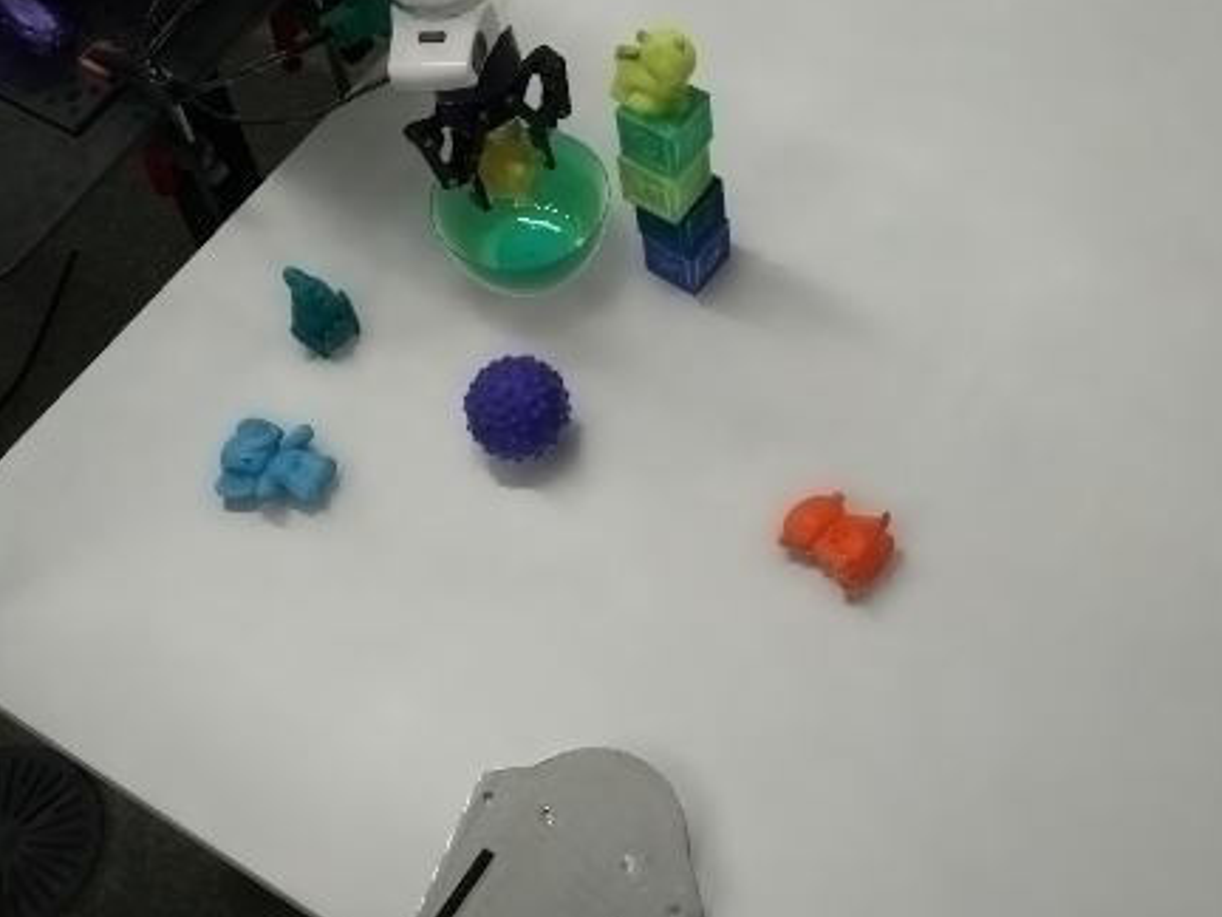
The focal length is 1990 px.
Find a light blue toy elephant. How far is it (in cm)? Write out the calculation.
Location: (284, 468)
Opposite edges: (221, 456), (335, 467)
Apparent size = √((335 - 221)² + (467 - 456)²) = 115 px
Real size ≈ 9.1 cm
Depth = focal length · real size / apparent size = 1990 · 9.1 / 115 = 157.5 cm
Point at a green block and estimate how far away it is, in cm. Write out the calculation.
Location: (671, 140)
Opposite edges: (622, 150), (712, 124)
Apparent size = √((712 - 622)² + (150 - 124)²) = 94 px
Real size ≈ 7.4 cm
Depth = focal length · real size / apparent size = 1990 · 7.4 / 94 = 156.7 cm
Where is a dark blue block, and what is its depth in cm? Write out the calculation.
Location: (702, 227)
Opposite edges: (648, 237), (723, 206)
Apparent size = √((723 - 648)² + (237 - 206)²) = 81 px
Real size ≈ 6.8 cm
Depth = focal length · real size / apparent size = 1990 · 6.8 / 81 = 167.1 cm
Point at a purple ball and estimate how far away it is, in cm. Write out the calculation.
Location: (524, 425)
Opposite edges: (464, 408), (571, 408)
Apparent size = 571 - 464 = 107 px
Real size ≈ 8.4 cm
Depth = focal length · real size / apparent size = 1990 · 8.4 / 107 = 156.2 cm
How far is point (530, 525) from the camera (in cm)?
158.6
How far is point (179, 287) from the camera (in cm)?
172.2
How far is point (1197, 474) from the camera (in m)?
1.601
